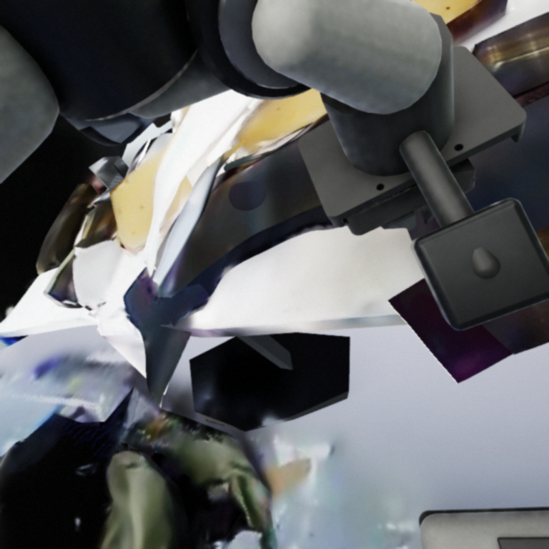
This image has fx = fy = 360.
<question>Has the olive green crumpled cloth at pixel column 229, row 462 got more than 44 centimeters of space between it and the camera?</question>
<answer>yep</answer>
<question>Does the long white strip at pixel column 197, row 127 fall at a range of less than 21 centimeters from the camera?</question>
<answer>nope</answer>
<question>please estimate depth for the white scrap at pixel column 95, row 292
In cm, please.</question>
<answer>The distance between the camera and the white scrap at pixel column 95, row 292 comes out to 53.3 centimeters.</answer>
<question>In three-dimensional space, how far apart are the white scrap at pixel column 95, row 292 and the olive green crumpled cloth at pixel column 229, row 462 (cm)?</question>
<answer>A straight line from the white scrap at pixel column 95, row 292 to the olive green crumpled cloth at pixel column 229, row 462 would be 77.7 centimeters long.</answer>
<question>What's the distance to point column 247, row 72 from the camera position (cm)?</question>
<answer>In this image, the depth of point column 247, row 72 is roughly 11.5 centimeters.</answer>
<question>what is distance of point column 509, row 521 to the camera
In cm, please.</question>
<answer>The distance from the camera to point column 509, row 521 is 65.5 centimeters.</answer>
